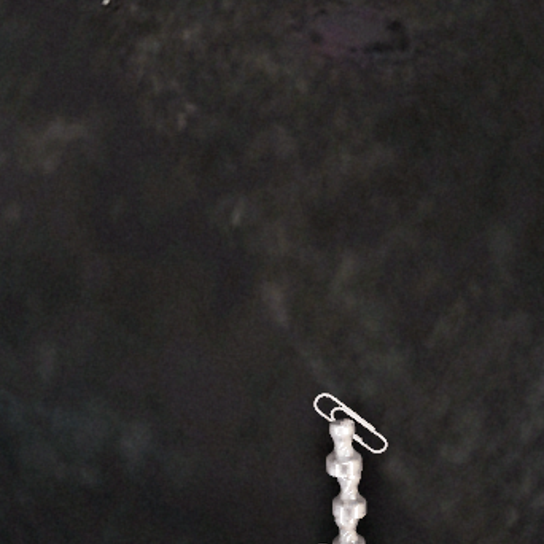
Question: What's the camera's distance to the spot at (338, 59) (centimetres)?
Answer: 14.2 centimetres

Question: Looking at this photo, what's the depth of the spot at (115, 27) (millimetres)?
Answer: 153 millimetres

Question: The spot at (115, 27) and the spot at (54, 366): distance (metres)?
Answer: 0.121 metres

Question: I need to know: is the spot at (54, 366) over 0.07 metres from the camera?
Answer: yes

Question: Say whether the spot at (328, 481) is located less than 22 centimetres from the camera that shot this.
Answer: yes

